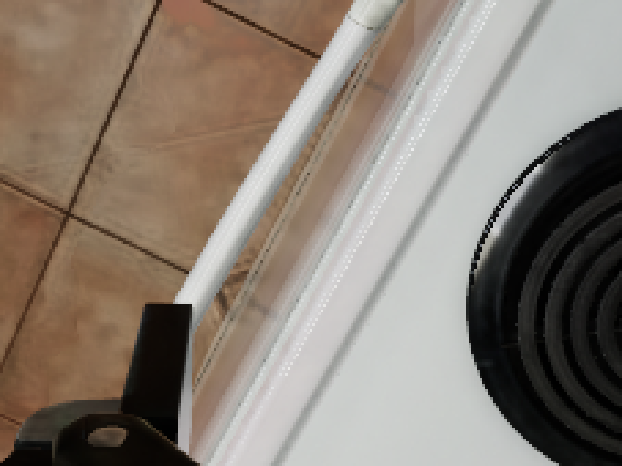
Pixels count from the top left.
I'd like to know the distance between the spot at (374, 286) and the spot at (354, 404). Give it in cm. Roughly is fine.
About 6 cm.
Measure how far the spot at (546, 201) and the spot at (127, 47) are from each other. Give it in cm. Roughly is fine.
About 100 cm.
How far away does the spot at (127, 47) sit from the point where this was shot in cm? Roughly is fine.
About 137 cm.
